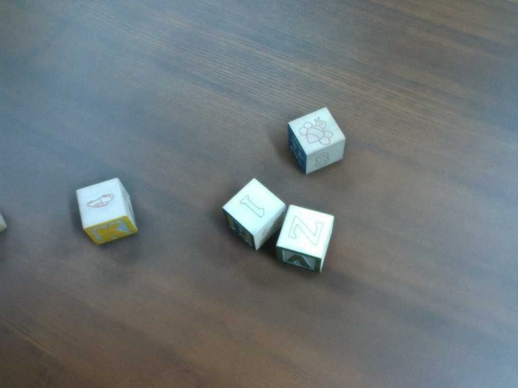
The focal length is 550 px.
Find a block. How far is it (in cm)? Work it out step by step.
Location: (296, 236)
Edges: (280, 231), (327, 244)
Span in pixels = sqrt((327 - 280)^2 + (244 - 231)^2) = 49 px
Actual span: about 3.1 cm
Depth = focal length * actual span / span in pixels = 550 * 3.1 / 49 = 34.8 cm
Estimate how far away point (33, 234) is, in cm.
38.8
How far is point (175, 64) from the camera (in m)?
0.449
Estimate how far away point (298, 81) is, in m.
0.434
